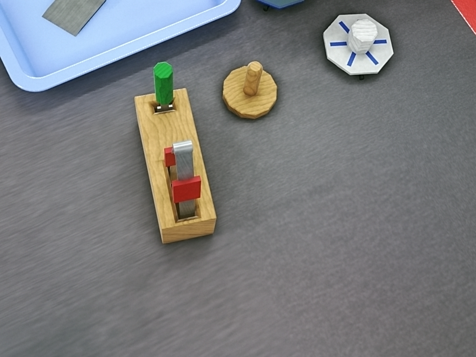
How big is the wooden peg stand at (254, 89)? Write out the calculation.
Real size ≈ 5.9 cm
Opposite edges: (225, 104), (273, 80)
Apparent size = √((273 − 225)² + (104 − 80)²) = 54 px
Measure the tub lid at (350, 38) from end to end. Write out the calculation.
Real size ≈ 7.6 cm
Opposite edges: (331, 23), (384, 64)
Apparent size = √((384 − 331)² + (64 − 23)²) = 67 px
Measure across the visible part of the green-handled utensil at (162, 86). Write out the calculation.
Real size ≈ 1.7 cm
Opposite edges: (154, 87), (173, 86)
Apparent size = √((173 − 154)² + (87 − 86)²) = 19 px
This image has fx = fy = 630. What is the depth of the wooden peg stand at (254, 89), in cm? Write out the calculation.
Depth = focal length × real size / apparent size = 630 × 5.9 / 54 = 68.8 cm
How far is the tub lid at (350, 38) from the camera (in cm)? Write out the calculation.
Depth = focal length × real size / apparent size = 630 × 7.6 / 67 = 71.5 cm
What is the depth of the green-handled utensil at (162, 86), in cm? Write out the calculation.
Depth = focal length × real size / apparent size = 630 × 1.7 / 19 = 56.4 cm
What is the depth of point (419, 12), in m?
0.747
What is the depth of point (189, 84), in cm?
68.7
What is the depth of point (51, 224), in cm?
62.0
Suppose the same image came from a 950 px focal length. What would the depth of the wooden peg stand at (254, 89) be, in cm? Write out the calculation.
Depth = focal length × real size / apparent size = 950 × 5.9 / 54 = 103.8 cm
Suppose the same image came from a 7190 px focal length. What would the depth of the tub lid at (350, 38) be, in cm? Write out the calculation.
Depth = focal length × real size / apparent size = 7190 × 7.6 / 67 = 815.6 cm
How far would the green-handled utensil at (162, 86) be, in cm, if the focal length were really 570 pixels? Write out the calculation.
Depth = focal length × real size / apparent size = 570 × 1.7 / 19 = 51.0 cm
